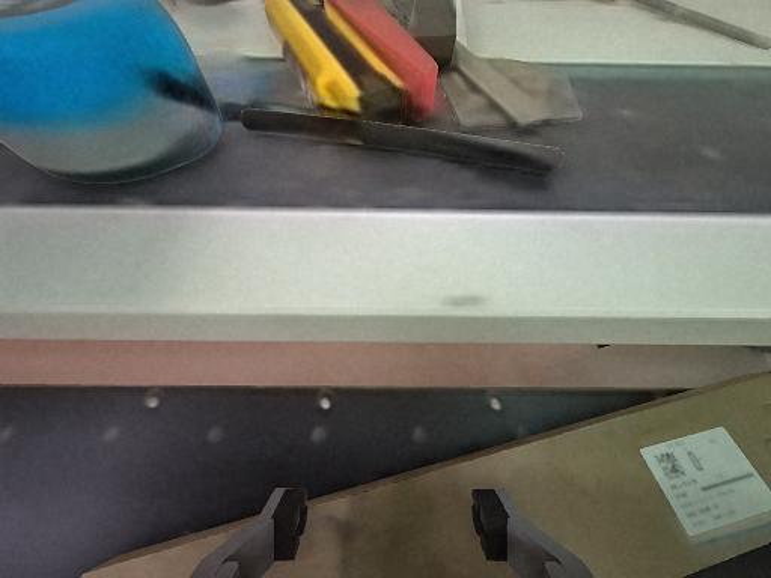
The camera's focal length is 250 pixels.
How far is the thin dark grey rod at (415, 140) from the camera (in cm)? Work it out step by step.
Physical size ≈ 12.7 cm
Endpoints: (241, 116), (562, 161)
Apparent size = √((562 − 241)² + (161 − 116)²) = 324 px
Depth = focal length × physical size / apparent size = 250 × 12.7 / 324 = 9.8 cm
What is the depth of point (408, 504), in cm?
13.9
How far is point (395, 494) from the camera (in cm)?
14.1
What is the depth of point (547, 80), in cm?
13.1
